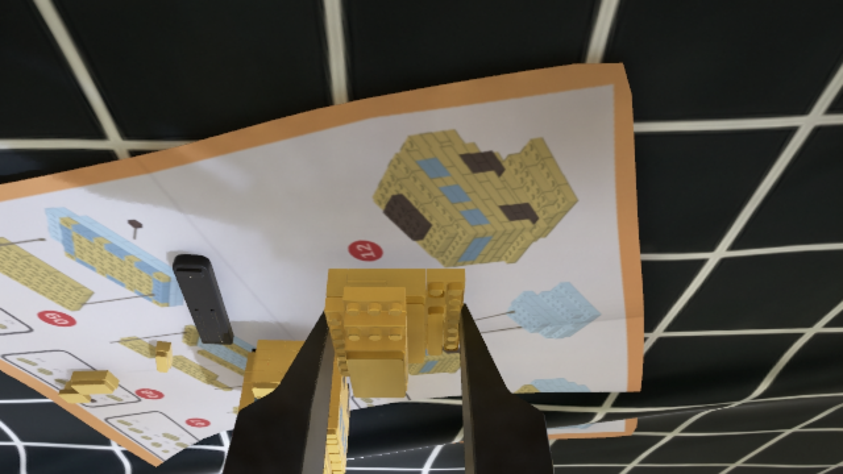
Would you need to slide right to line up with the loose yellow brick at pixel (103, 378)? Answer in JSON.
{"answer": false}
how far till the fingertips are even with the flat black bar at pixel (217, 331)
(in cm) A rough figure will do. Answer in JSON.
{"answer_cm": 2}
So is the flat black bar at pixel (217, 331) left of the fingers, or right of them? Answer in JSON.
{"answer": "left"}
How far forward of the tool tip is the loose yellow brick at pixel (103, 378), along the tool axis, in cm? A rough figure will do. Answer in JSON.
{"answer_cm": 3}
